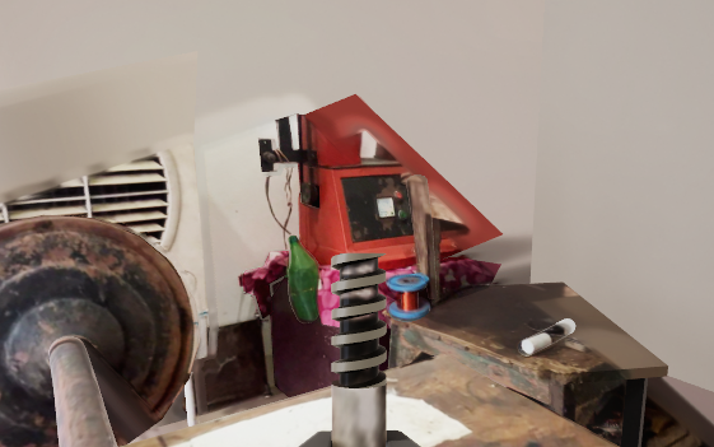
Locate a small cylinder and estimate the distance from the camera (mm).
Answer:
(541,338), 1608 mm

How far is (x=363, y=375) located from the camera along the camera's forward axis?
0.08m

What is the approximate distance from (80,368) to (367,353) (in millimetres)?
655

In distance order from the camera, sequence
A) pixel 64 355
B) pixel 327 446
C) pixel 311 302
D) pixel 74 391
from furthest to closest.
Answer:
pixel 311 302 → pixel 64 355 → pixel 74 391 → pixel 327 446

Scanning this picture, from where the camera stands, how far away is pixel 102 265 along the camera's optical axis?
2.923ft

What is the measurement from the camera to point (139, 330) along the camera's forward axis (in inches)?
35.63

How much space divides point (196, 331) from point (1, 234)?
33.2 centimetres

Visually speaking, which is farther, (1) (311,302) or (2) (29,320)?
(1) (311,302)

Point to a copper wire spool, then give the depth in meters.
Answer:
[409,290], 1.853 meters

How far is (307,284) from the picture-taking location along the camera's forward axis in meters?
1.97

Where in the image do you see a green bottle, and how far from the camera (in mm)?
(307,307), 1972 mm

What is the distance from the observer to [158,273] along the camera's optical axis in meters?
0.95

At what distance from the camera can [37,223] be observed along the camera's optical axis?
0.87m

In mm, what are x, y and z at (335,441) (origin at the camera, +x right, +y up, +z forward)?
(-3, -32, 83)

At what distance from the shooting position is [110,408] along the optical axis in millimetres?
893

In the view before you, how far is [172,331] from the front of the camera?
37.52 inches

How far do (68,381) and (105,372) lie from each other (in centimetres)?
28.3

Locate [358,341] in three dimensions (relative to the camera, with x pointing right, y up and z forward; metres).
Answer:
(0.000, -0.017, 0.082)

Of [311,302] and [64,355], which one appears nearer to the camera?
[64,355]

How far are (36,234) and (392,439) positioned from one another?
0.92 meters
